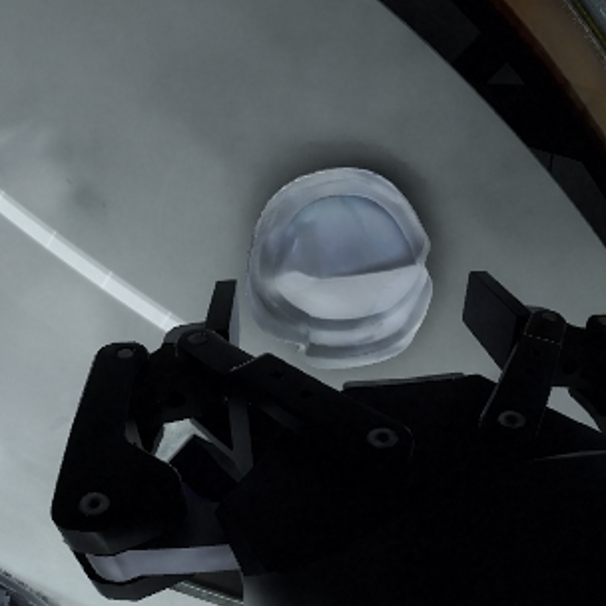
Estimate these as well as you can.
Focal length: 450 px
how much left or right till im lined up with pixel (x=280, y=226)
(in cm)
Left by 2.6 cm.
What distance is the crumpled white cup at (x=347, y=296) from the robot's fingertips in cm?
Roughly 2.0 cm.
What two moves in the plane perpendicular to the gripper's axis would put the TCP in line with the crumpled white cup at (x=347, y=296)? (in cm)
Right by 0.2 cm / down by 1.2 cm.
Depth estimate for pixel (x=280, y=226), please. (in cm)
Roughly 18.5 cm.
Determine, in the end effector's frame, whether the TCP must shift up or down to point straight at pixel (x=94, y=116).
Up.
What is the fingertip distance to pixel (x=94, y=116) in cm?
Roughly 12.7 cm.
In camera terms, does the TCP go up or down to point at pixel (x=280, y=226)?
Up.
